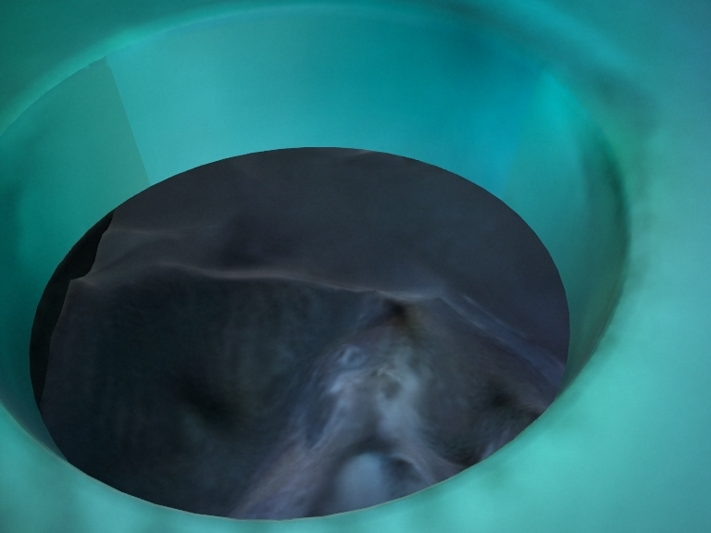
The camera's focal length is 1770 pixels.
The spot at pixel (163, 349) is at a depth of 0.543 metres.
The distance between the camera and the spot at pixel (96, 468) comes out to 0.519 metres.
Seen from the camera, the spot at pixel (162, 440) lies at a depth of 0.526 metres.
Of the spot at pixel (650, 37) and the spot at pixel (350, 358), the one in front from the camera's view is the spot at pixel (650, 37).
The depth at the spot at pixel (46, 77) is 0.397 metres.
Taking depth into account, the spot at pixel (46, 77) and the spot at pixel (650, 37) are 0.135 metres apart.
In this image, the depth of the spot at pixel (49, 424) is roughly 0.525 metres.
